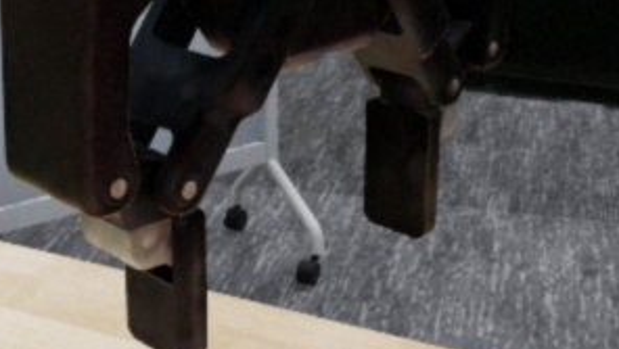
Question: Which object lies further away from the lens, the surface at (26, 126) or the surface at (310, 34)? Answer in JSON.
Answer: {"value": "surface at (310, 34)"}

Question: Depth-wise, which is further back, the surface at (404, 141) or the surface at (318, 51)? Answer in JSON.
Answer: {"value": "surface at (404, 141)"}

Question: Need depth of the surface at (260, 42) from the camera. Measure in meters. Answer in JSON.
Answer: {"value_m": 0.211}

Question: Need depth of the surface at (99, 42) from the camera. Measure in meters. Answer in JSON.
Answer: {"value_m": 0.185}

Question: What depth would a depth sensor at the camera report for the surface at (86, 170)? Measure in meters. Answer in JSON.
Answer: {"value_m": 0.191}

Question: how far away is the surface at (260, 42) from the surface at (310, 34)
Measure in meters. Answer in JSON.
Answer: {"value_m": 0.024}

